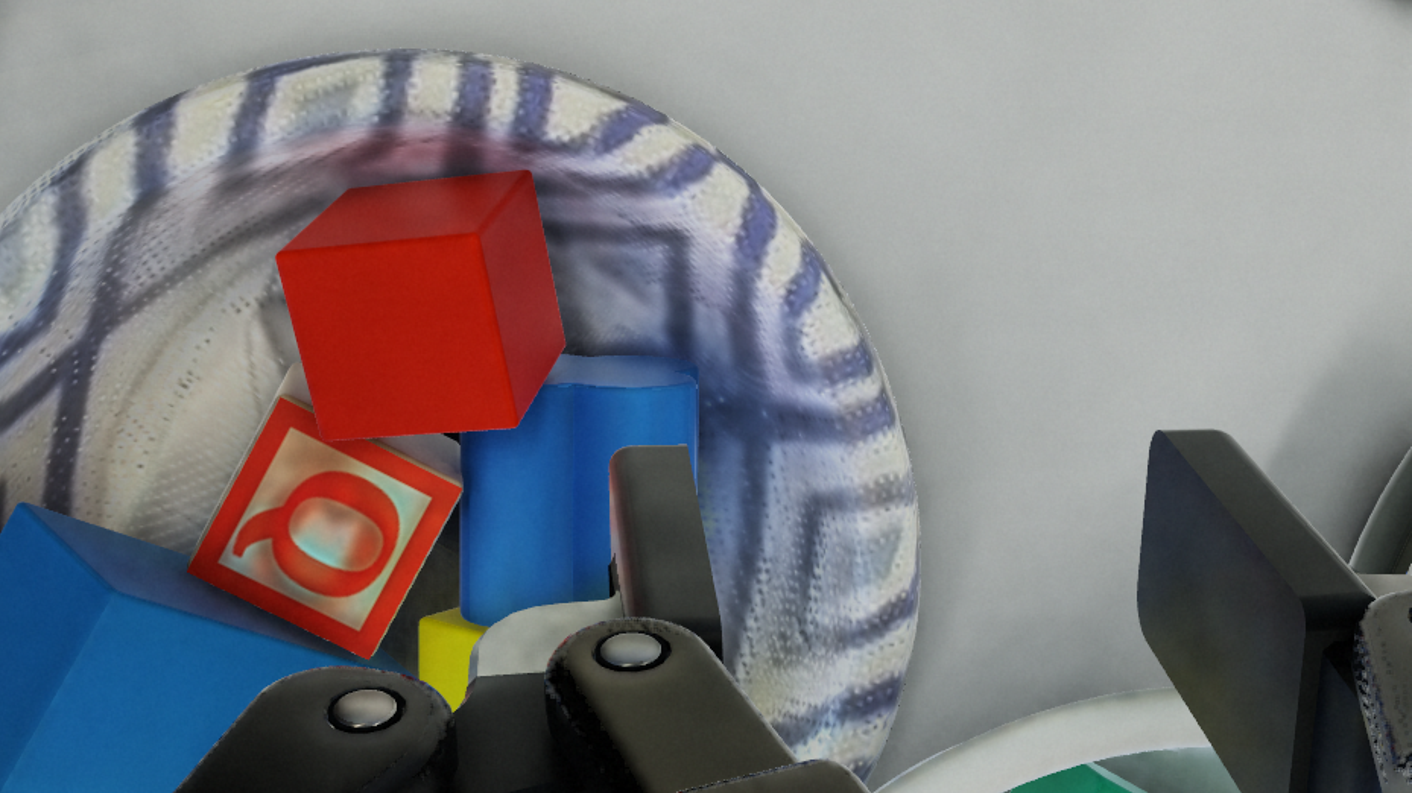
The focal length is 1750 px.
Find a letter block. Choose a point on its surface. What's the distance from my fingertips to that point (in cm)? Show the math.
Where the fingertips would meet: pixel (910, 516), depth ≈ 17.2 cm
Letter block: pixel (313, 535), depth ≈ 25.5 cm
Forward = object depth − fingertip depth = 25.5 − 17.2 = 8.3 cm
Right of the fingertips ≈ -7.4 cm
Down from the fingertips ≈ 1.4 cm
Total distance = √(forward² + right² + down²) = √(8.3² + (-7.4)² + 1.4²) = 11.2 cm
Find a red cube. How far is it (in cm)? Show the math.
Location: (414, 339)
Opposite edges: (292, 323), (556, 294)
Apparent span = √((556 − 292)² + (323 − 294)²) = 266 px
True span ≈ 4.0 cm
Distance = focal length × true span / apparent span = 1750 × 4.0 / 266 = 26.3 cm
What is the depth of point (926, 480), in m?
0.296
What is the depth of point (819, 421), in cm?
25.8
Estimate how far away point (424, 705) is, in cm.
11.7
